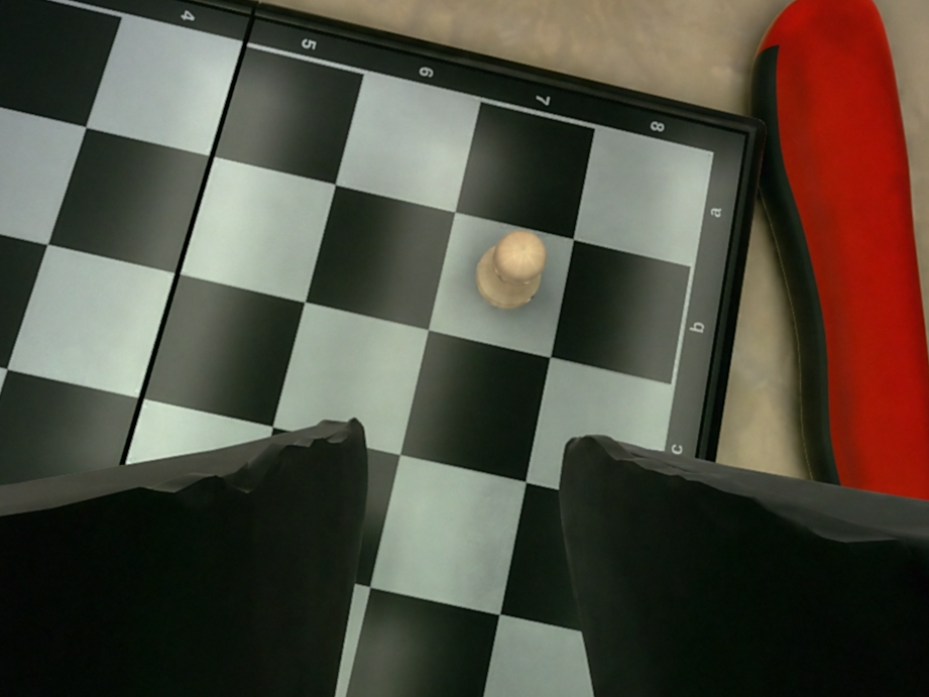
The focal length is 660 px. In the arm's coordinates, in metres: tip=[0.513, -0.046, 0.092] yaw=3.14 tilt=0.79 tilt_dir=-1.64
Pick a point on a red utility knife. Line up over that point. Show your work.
Red utility knife: at (855, 401)
Where the gripper would land: (442, 420)
Offset right in the picture ≈ 0.110 m
Offset up in the picture ≈ 0.005 m
Picture right, in the arm's axes = (cos(yaw), sin(yaw)) = (cos(3.14), sin(3.14)) = (-1.000, 0.002)
Picture up, in the arm's axes = (-sin(yaw), cos(yaw)) = (-0.002, -1.000)
Move = offset right * picture right + offset up * picture up = 0.110 * (-1.000, 0.002) + 0.005 * (-0.002, -1.000) = (-0.110, -0.005) m
Target = tip + move = (0.513, -0.046) + (-0.110, -0.005) = (0.403, -0.051) m
Distance to move = sqrt((-0.110)^2 + (-0.005)^2) = 0.110 m
Already lined up (within 0.02 m)? 0.110 >= 0.02, so no
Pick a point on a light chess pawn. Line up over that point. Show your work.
Light chess pawn: at (511, 275)
Where the gripper would land: (442, 420)
Offset right in the picture ≈ 0.014 m
Offset up in the picture ≈ 0.031 m
Picture right, in the arm's axes = (cos(yaw), sin(yaw)) = (cos(3.14), sin(3.14)) = (-1.000, 0.002)
Picture up, in the arm's axes = (-sin(yaw), cos(yaw)) = (-0.002, -1.000)
Move = offset right * picture right + offset up * picture up = 0.014 * (-1.000, 0.002) + 0.031 * (-0.002, -1.000) = (-0.014, -0.031) m
Target = tip + move = (0.513, -0.046) + (-0.014, -0.031) = (0.499, -0.077) m
Distance to move = sqrt((-0.014)^2 + (-0.031)^2) = 0.034 m
Already lined up (within 0.02 m)? 0.034 >= 0.02, so no
